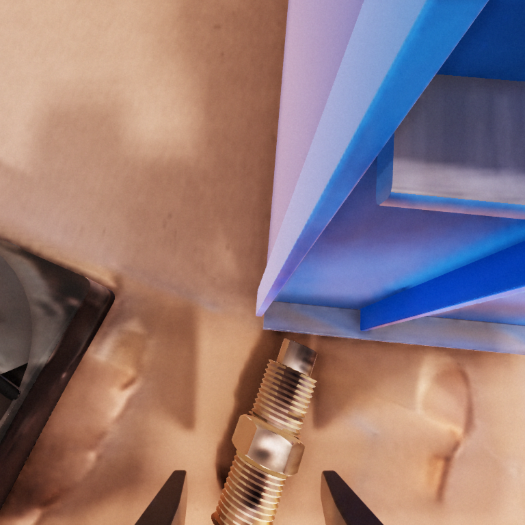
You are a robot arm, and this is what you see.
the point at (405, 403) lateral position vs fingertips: Right: 2.3 inches.
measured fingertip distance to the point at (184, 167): 5.0 inches.
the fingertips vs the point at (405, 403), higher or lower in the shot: Lower.
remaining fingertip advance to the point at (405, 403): 0.9 inches.
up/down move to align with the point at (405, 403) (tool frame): Up: 0.5 inches.
